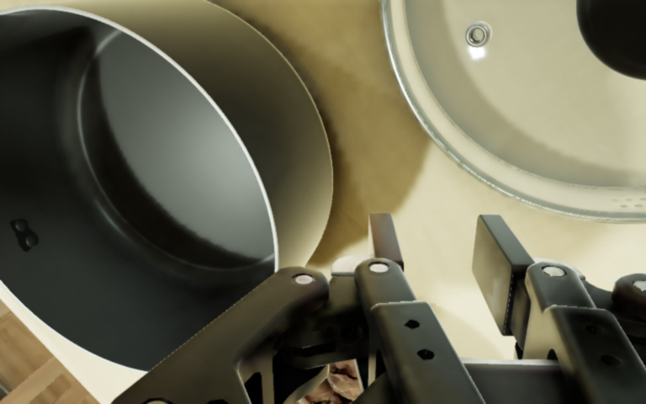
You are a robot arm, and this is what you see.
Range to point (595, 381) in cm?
8.1 cm
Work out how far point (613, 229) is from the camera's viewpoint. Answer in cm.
26.7 cm
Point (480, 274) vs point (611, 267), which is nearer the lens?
Point (480, 274)
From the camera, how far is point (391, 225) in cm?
15.6 cm
